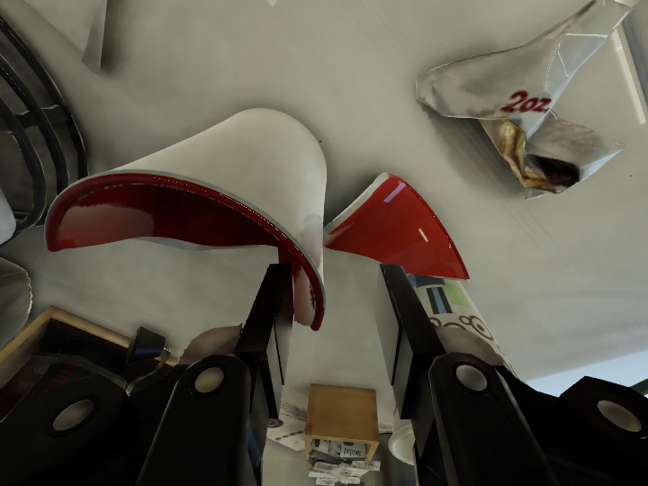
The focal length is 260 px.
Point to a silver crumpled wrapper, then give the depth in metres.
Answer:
(516, 96), 0.108 metres

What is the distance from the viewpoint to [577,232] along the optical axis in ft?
0.611

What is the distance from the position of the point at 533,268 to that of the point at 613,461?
0.711ft

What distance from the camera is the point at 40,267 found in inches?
10.08

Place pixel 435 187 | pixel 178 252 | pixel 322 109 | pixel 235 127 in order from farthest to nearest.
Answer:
pixel 178 252
pixel 435 187
pixel 322 109
pixel 235 127

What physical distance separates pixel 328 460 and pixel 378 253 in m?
0.316

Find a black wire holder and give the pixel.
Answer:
(7,120)

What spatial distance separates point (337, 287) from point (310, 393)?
198 millimetres

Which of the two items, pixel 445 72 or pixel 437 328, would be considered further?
pixel 445 72

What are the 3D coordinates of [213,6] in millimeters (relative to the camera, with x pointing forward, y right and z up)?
(127, -52, 112)

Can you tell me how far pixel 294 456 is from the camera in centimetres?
51.3

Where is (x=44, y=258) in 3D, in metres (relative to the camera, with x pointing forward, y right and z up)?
(0.247, -0.260, -0.015)

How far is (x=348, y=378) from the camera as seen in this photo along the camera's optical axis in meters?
0.346

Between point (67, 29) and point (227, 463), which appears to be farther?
point (67, 29)

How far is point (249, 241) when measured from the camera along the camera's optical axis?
0.167 meters

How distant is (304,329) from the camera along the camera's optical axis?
0.286 meters

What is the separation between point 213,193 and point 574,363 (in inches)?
15.70

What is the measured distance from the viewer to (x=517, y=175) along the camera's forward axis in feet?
0.431

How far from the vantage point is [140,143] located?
0.172 meters
